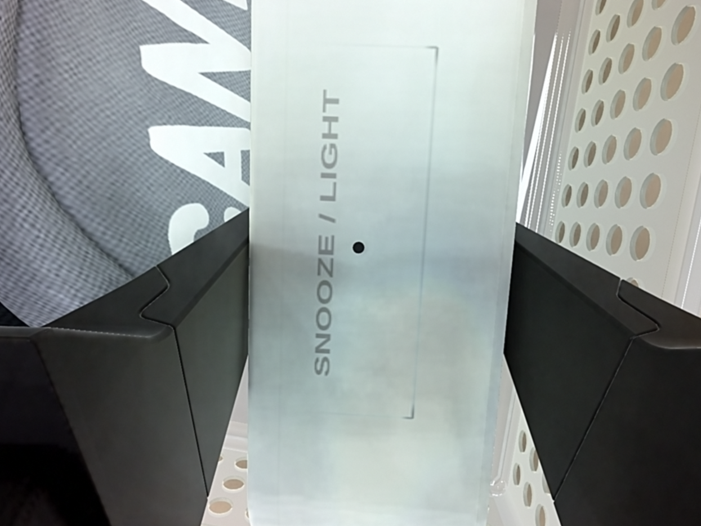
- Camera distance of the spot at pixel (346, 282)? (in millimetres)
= 89
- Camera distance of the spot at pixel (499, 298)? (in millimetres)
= 88
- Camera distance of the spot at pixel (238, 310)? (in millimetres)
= 87
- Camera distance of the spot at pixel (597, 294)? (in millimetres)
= 74
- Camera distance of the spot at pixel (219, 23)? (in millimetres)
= 145
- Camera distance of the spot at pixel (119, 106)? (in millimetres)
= 121
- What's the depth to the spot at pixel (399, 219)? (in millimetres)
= 86
